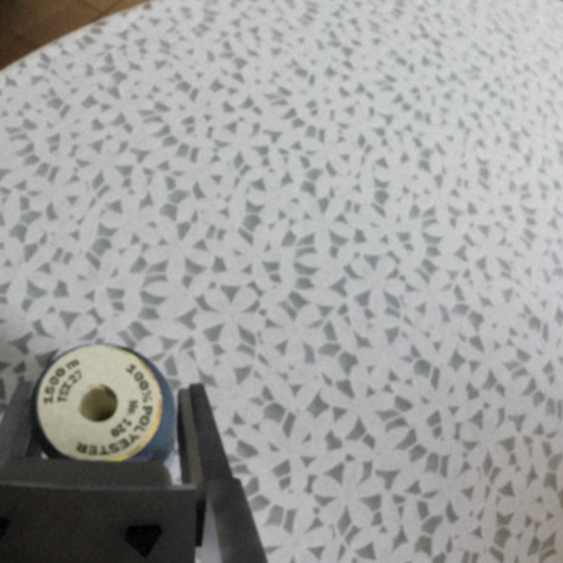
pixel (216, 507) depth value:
11.3 cm
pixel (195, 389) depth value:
16.5 cm
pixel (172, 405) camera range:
13.5 cm
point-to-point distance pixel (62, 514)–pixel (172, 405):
7.9 cm
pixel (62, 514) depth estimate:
5.6 cm
